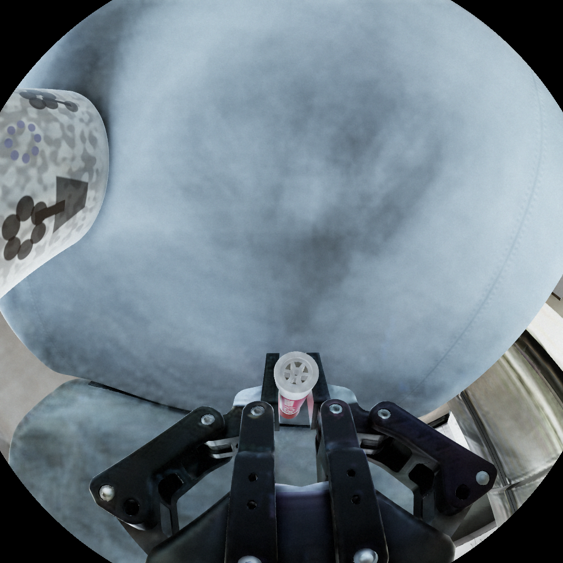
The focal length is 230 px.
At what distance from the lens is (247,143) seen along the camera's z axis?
0.087 meters

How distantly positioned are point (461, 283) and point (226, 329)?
15.1 centimetres

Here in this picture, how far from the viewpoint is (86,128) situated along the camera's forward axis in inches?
2.25

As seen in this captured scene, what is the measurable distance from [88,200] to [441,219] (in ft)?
0.589

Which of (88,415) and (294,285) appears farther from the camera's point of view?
(88,415)

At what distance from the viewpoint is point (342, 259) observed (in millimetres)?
113

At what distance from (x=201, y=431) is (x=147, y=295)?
9.2 cm

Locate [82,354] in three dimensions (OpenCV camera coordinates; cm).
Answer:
(-18.8, 7.0, 14.8)

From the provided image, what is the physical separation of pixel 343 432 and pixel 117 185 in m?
0.150

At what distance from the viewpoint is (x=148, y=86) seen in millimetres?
66

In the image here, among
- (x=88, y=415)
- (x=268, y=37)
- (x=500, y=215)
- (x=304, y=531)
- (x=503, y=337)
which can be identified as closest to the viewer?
(x=304, y=531)

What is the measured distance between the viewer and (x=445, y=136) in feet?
0.246

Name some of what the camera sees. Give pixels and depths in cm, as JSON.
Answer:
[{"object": "marker", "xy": [297, 385], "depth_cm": 8.3}]

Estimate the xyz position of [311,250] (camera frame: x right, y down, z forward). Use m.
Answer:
(0.015, -0.015, 0.111)

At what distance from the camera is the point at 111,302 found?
122 mm

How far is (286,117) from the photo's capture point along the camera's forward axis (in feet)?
0.266

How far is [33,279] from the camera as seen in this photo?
104 mm

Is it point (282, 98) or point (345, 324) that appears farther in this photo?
point (345, 324)
